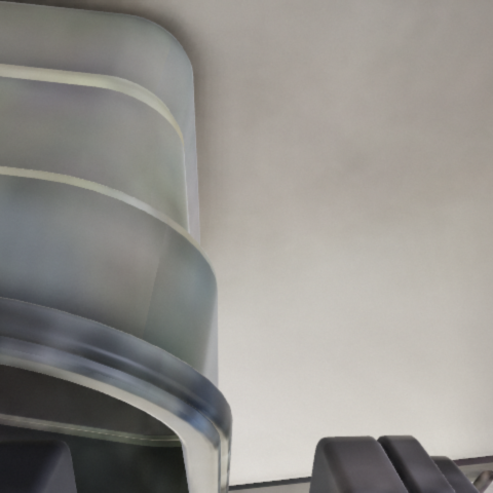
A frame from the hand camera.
Is point (55, 430) positioned to the left or right of the gripper in this frame?
left
Question for the scene: gripper goes 6 centimetres ahead in its facing direction — is point (428, 173) still beyond it? Return a boolean.
false
Is point (420, 270) beyond where the jaws end up after a 11 centimetres advance along their pointing direction? Return a boolean.
false
Is point (428, 173) right of the gripper or left of it?
right
How far apart sideways are the gripper tips and point (420, 270), and in what direction? Roughly is fine. Spell it out.
right by five centimetres
